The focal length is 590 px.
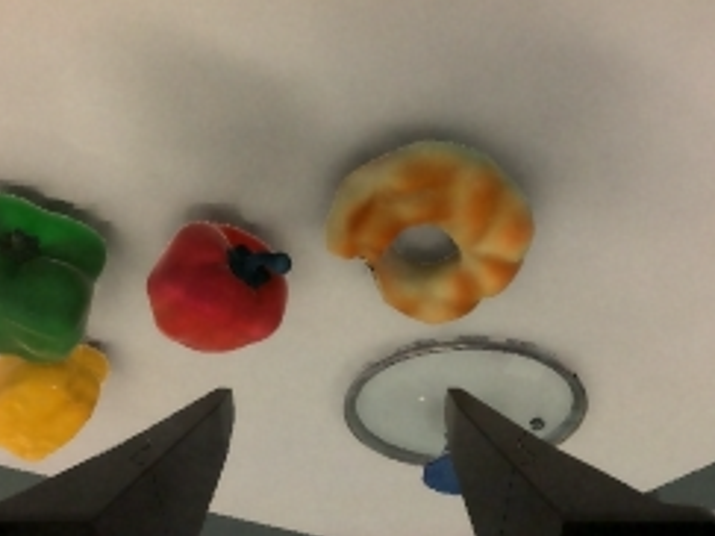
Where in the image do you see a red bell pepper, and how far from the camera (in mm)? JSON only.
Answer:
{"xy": [204, 275], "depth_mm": 264}

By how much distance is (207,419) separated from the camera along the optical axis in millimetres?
140

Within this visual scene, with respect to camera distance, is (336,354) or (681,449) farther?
(681,449)

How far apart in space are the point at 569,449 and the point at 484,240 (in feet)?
0.89

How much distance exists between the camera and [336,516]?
59.4cm

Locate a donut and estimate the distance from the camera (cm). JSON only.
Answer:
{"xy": [434, 172], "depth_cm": 25.9}

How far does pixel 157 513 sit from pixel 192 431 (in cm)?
2.1

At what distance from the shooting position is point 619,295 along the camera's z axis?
33.7 centimetres

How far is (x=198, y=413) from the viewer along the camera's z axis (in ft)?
0.46

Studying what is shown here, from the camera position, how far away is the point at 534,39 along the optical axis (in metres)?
0.24

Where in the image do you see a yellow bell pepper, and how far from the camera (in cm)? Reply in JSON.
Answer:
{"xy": [48, 407], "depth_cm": 35.8}

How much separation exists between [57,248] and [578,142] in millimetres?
245

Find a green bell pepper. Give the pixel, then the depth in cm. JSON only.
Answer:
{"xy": [39, 301], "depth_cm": 26.3}

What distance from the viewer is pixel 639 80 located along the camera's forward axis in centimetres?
24.7

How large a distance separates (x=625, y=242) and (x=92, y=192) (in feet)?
0.89

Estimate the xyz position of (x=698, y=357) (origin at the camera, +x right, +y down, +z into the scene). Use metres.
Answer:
(0.216, 0.058, 0.373)

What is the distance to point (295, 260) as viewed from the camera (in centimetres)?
32.9

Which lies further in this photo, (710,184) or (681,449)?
(681,449)

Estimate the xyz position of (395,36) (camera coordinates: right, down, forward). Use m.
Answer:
(0.015, -0.088, 0.239)

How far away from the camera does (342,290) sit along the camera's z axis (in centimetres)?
34.4
